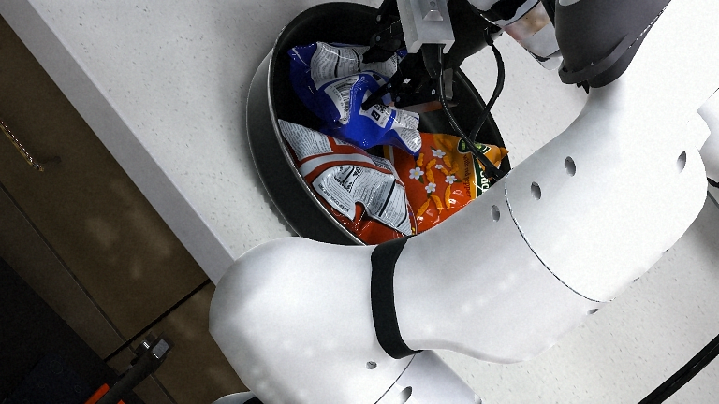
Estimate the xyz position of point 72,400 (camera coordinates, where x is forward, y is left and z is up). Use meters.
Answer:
(2.166, 0.235, -0.163)

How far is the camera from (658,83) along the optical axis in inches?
67.78

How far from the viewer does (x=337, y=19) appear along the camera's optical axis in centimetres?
242.4

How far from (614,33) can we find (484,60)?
0.900 metres

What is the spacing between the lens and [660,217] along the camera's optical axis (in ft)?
5.567

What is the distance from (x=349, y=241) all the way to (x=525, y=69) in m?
0.436

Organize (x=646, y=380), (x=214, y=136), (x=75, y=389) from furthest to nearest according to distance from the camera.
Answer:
(x=646, y=380), (x=214, y=136), (x=75, y=389)

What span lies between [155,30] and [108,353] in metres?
0.309

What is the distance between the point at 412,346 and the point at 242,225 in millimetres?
537

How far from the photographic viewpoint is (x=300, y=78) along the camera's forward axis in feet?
7.841

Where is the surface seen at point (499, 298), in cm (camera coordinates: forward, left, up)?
(173.4, -9.2, -6.4)

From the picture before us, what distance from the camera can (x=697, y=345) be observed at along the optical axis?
2608 mm

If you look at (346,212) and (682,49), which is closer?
(682,49)

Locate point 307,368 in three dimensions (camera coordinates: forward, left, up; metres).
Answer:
(1.790, 0.035, -0.113)

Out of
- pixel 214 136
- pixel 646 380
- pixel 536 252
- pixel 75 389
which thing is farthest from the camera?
pixel 646 380

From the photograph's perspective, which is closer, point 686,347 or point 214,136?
point 214,136

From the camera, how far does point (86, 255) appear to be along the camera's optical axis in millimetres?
2386

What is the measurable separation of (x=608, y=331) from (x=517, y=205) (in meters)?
0.826

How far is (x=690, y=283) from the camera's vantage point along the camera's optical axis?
2649 millimetres

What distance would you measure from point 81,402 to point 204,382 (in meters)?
0.226

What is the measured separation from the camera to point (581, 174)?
170.0 cm

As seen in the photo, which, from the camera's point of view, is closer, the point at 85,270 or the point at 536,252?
the point at 536,252

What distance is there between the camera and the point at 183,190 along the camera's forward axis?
2257mm
